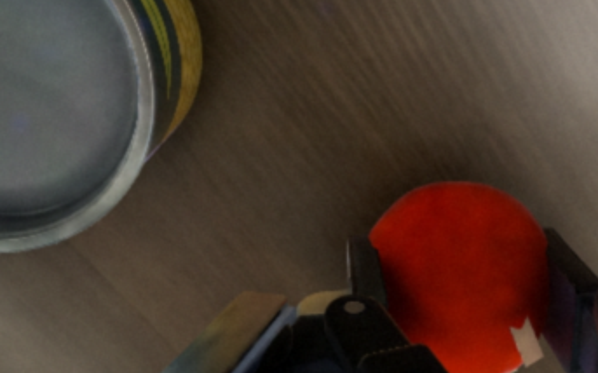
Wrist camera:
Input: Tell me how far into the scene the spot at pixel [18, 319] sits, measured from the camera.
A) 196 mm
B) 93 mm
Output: A) 196 mm
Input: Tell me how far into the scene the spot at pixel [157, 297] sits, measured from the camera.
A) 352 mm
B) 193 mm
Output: B) 193 mm
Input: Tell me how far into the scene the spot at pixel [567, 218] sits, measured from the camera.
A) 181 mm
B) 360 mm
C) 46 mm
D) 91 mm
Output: A) 181 mm
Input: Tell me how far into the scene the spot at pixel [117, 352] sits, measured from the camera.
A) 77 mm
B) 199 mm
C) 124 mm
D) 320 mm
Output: B) 199 mm
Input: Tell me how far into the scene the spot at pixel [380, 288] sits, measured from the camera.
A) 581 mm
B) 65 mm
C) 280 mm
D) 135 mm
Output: D) 135 mm
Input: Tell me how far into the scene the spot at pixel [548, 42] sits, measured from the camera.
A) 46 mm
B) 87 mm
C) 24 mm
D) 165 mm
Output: D) 165 mm
